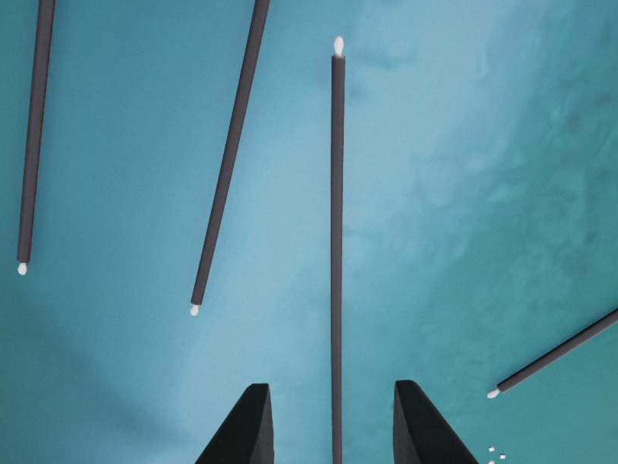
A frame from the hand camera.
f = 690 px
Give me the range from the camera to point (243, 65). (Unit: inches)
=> 4.2 in
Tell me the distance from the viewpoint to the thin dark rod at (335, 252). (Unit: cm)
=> 12.4 cm
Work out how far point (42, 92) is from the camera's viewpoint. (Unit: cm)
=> 10.9 cm
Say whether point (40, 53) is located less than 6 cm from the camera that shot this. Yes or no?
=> No
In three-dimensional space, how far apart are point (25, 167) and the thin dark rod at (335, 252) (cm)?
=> 5.5 cm
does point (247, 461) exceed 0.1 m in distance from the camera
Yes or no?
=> No
